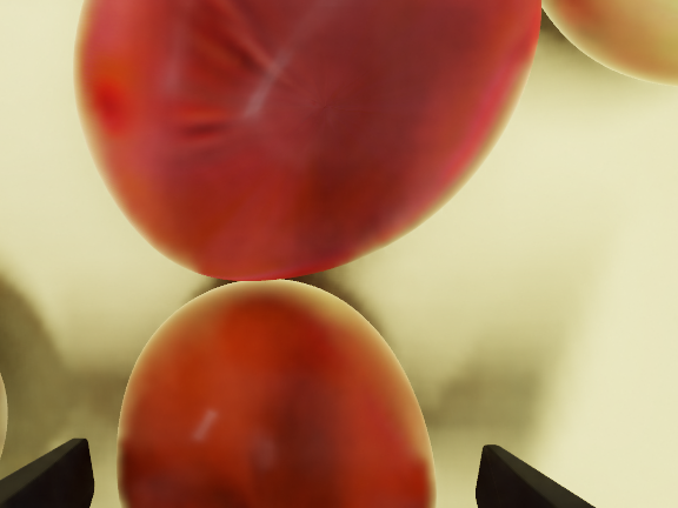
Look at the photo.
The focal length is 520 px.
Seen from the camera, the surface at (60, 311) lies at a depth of 137 mm.
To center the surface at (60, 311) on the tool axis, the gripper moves 60 mm to the left and 18 mm up.
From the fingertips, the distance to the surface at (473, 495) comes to 78 mm.
